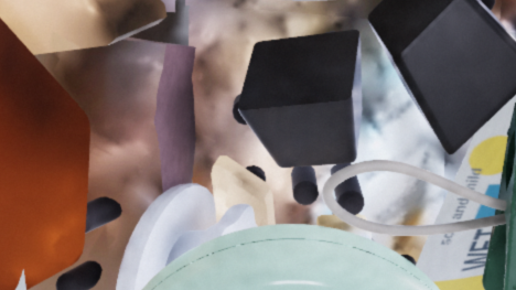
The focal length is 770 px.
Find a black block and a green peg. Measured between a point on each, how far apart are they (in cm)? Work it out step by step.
Black block: at (281, 86), depth ≈ 17.5 cm
Green peg: at (514, 232), depth ≈ 17.8 cm
Offset in the image plane ≈ 6.3 cm
Depth offset = 17.8 - 17.5 = 0.3 cm
Total distance = √(offset in the image plane² + depth offset²) = √(6.3² + 0.3²) = 6.3 cm
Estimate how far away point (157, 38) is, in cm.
24.0
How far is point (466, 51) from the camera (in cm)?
17.6
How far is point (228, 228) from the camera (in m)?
0.18
